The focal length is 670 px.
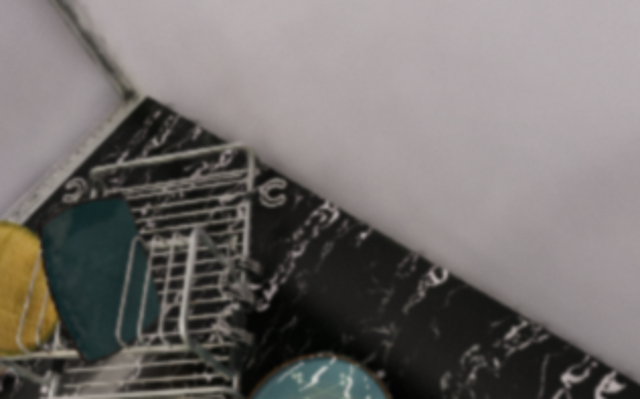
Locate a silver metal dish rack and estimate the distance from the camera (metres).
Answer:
(242, 296), 0.967 metres

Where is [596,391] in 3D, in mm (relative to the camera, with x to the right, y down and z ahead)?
(342, 243, 863)

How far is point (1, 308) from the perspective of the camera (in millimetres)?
846

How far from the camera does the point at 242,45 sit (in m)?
0.90

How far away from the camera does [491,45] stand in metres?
0.56

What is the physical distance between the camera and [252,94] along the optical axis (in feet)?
3.31

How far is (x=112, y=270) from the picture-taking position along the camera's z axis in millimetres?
846

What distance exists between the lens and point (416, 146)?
788mm

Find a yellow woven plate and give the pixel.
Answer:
(3, 274)

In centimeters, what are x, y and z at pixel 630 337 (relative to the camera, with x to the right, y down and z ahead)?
(35.3, 16.0, 79.8)

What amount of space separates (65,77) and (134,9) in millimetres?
333

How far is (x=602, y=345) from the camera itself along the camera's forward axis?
0.87m

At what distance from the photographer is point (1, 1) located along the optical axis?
3.781ft

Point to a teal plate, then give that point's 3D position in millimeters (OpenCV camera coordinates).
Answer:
(90, 231), at (-290, 41, 822)
